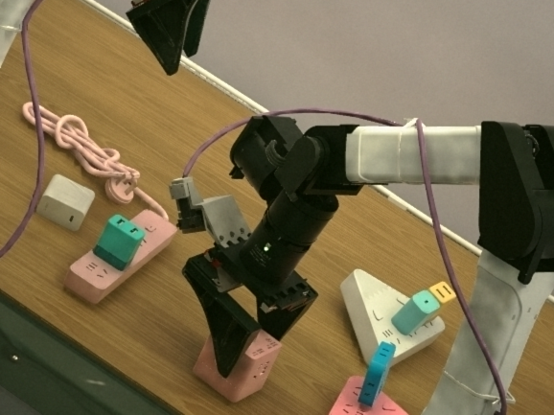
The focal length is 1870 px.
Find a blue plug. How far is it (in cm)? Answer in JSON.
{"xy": [376, 385], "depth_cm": 197.6}
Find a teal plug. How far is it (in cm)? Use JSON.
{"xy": [115, 232], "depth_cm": 200.3}
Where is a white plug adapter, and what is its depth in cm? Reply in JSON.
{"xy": [66, 194], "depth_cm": 209.7}
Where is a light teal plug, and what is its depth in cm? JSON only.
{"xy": [408, 323], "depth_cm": 215.6}
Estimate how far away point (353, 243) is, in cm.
237.3
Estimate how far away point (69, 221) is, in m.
2.09
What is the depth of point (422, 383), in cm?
215.9
